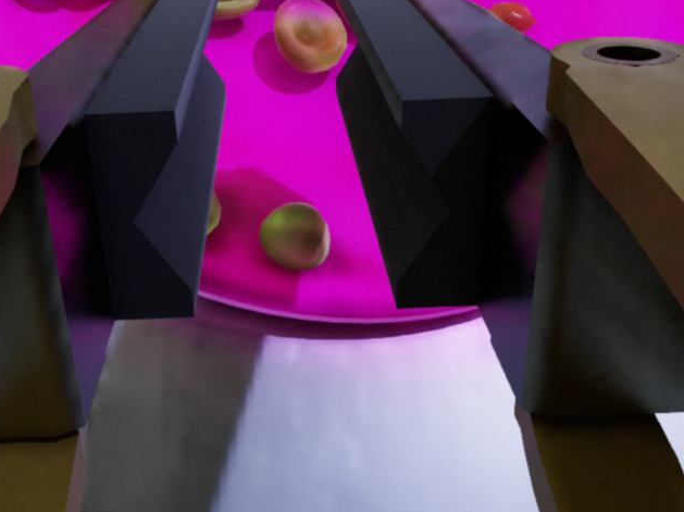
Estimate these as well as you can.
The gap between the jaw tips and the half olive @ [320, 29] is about 4 centimetres.
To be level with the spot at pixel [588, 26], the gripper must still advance 5 centimetres.
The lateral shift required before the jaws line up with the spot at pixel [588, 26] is 7 centimetres to the right.
